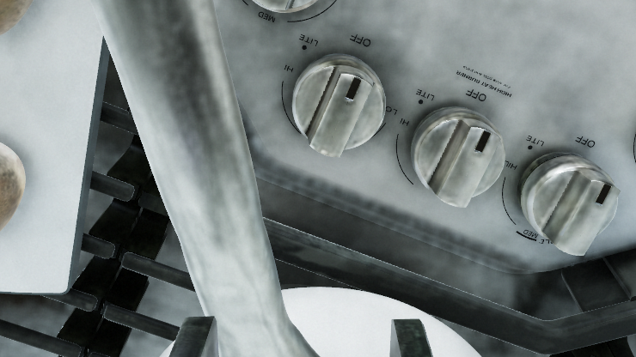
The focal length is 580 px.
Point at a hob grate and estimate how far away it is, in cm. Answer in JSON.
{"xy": [610, 304], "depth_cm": 30.6}
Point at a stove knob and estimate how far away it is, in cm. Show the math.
Position in the image: (450, 135)
Endpoints: (425, 121), (490, 186)
Apparent size = sqrt((490 - 425)**2 + (186 - 121)**2) = 92 px
Real size ~ 4.4 cm
Depth = focal length * real size / apparent size = 580 * 4.4 / 92 = 27.7 cm
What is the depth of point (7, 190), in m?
0.23
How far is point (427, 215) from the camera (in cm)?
30.5
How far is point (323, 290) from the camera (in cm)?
26.3
